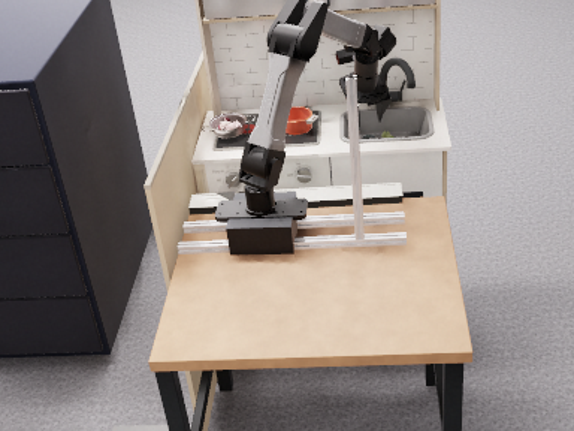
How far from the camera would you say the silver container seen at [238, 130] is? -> about 7.0 ft
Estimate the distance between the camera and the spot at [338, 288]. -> about 5.6 ft
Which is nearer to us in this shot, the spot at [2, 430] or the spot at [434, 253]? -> the spot at [434, 253]
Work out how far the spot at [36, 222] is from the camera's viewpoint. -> about 7.1 ft
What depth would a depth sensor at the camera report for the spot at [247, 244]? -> about 6.0 ft
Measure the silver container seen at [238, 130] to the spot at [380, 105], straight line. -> about 1.2 ft
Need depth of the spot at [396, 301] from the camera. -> about 5.4 ft
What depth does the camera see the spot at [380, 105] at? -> about 6.9 ft
